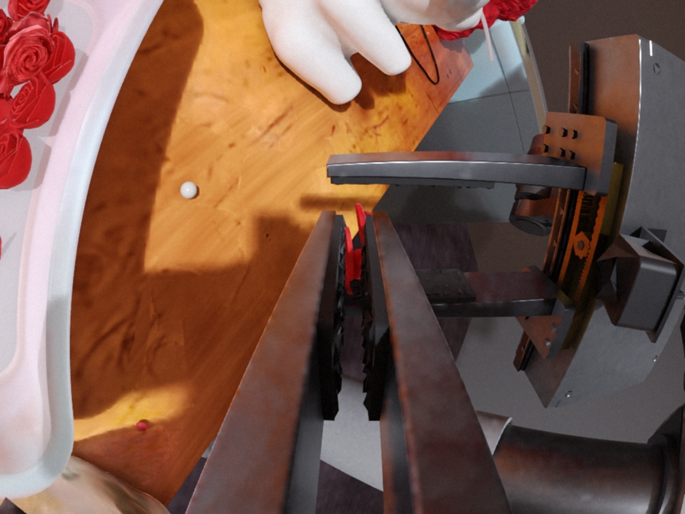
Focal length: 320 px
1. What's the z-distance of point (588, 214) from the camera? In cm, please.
Somewhere near 10.0 cm.
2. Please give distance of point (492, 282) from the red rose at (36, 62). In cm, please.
Estimated: 24.3 cm.
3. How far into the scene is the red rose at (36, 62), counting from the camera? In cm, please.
I'd say 8.7 cm.
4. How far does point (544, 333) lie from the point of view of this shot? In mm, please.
Maybe 115 mm.
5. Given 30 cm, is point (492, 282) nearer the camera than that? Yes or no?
yes
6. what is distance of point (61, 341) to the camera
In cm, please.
Around 8.3 cm.
